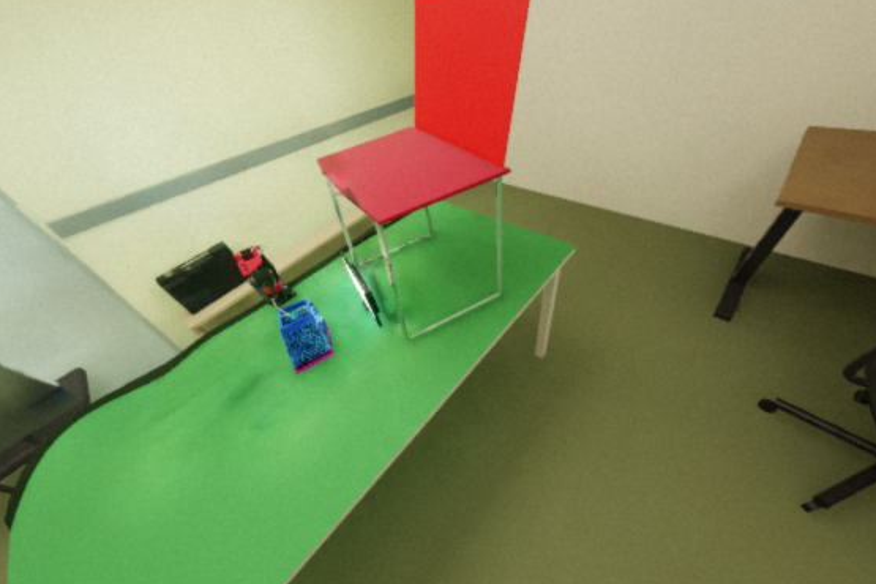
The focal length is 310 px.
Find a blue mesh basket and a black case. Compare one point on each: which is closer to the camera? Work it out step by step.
Blue mesh basket: at (319, 351), depth ~ 99.1 cm
Black case: at (213, 270), depth ~ 196.3 cm
Compare the depths: 99.1 < 196.3
Answer: blue mesh basket
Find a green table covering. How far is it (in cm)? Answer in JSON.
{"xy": [149, 501], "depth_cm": 80.0}
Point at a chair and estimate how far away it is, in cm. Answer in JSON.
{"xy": [477, 104], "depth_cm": 78.1}
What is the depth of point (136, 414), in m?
0.993
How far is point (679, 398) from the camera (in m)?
1.436
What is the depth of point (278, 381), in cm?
98.8
